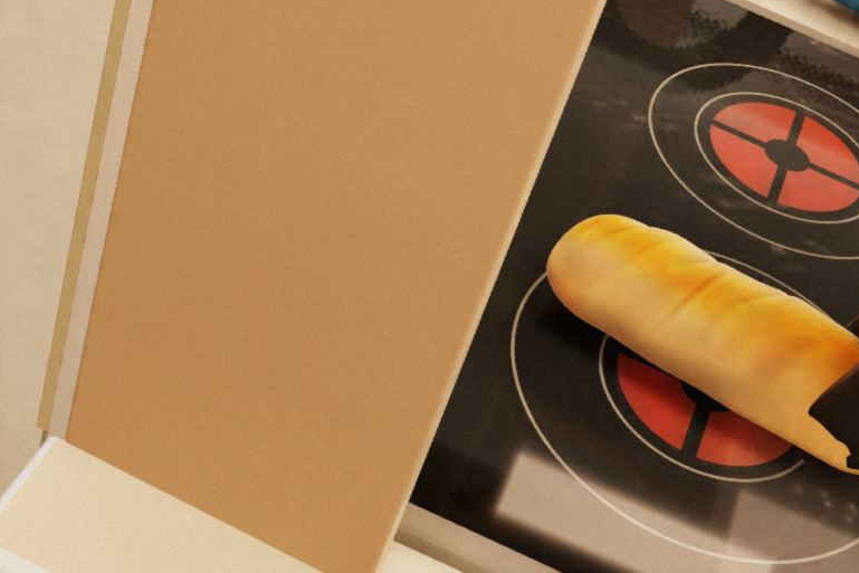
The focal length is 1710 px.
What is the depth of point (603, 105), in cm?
52.3
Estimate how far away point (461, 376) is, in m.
0.42
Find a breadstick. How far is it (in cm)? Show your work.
Position in the image: (594, 273)
Edges: (700, 390), (760, 282)
Size in the image = sqrt((760 - 700)^2 + (390 - 282)^2) = 124 px
Physical size: about 3.0 cm
Distance = focal length * physical size / size in the image = 1710 * 3.0 / 124 = 41.4 cm
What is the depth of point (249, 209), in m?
0.32
